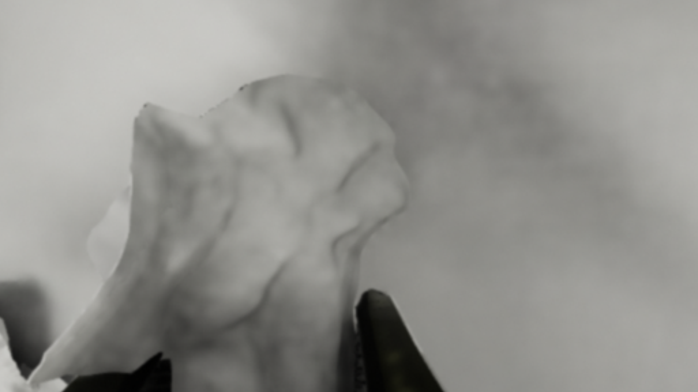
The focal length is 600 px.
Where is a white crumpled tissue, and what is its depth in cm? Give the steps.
Location: (201, 286)
Endpoints: (87, 245), (354, 300)
Span in the image = sqrt((354 - 87)**2 + (300 - 245)**2) = 273 px
Actual span ~ 3.9 cm
Depth = focal length * actual span / span in the image = 600 * 3.9 / 273 = 8.6 cm
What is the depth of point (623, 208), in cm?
14.3
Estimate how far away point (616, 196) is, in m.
0.142
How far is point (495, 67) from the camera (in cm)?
13.5
